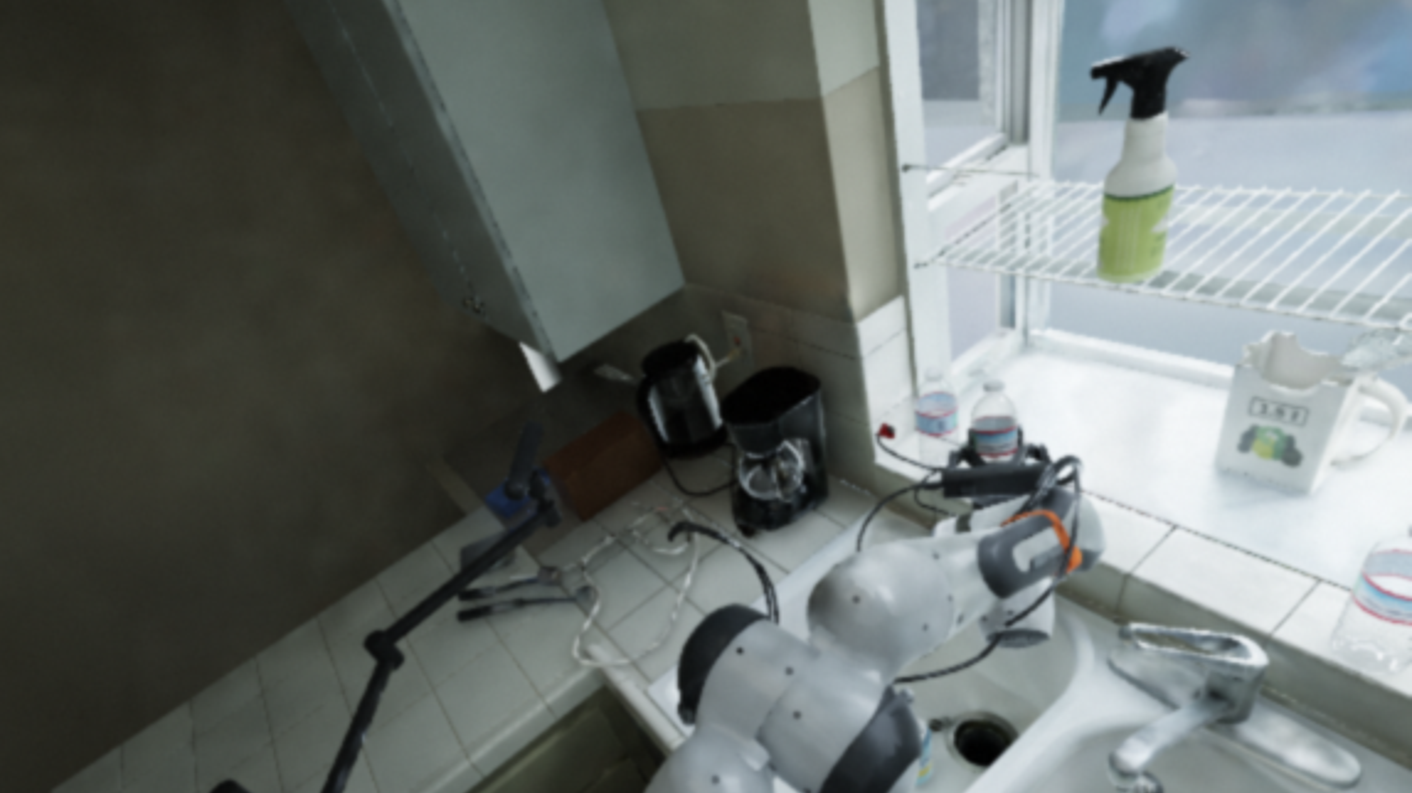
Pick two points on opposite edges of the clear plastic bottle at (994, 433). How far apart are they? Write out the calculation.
Actual span ~ 9.9 cm
Endpoints: (994, 391), (994, 459)
Span in the image = 459 - 391 = 68 px
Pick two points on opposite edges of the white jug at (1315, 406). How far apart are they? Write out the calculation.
Actual span ~ 17.8 cm
Endpoints: (1291, 489), (1331, 354)
Span in the image = sqrt((1331 - 1291)**2 + (489 - 354)**2) = 141 px
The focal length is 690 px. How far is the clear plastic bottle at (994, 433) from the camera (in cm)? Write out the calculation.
Distance from the camera = focal length * actual span / span in the image = 690 * 9.9 / 68 = 100.5 cm
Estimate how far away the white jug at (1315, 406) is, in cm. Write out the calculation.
Distance from the camera = focal length * actual span / span in the image = 690 * 17.8 / 141 = 87.1 cm
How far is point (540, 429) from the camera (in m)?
1.070
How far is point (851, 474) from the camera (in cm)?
133.7
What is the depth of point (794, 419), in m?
1.211
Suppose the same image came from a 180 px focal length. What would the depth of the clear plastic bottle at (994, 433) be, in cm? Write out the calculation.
Distance from the camera = focal length * actual span / span in the image = 180 * 9.9 / 68 = 26.2 cm
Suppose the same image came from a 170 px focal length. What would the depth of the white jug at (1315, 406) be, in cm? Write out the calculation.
Distance from the camera = focal length * actual span / span in the image = 170 * 17.8 / 141 = 21.5 cm
